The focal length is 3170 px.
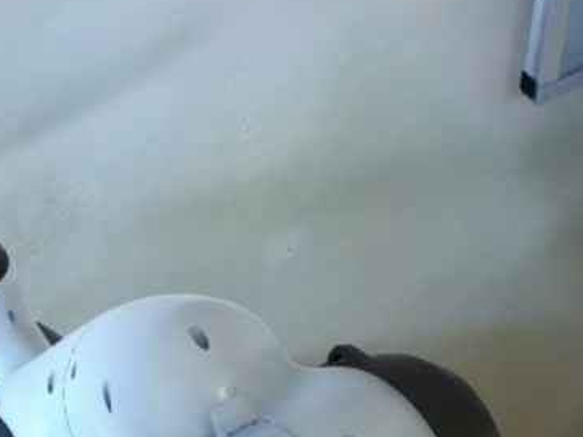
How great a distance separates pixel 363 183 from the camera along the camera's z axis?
2516 mm

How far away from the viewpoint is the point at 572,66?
8.382 ft

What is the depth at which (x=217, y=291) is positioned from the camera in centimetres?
248.9

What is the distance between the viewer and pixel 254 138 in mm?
2393

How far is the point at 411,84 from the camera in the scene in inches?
97.27

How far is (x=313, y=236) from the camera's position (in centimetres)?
252.1

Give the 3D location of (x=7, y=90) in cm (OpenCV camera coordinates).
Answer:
(-19.6, -8.8, 218.7)

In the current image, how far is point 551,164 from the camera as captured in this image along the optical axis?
2.663 meters

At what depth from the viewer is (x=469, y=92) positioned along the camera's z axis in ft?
8.283

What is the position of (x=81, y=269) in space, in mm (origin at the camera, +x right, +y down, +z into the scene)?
(-157, 38, 2365)

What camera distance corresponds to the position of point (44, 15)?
7.091 ft
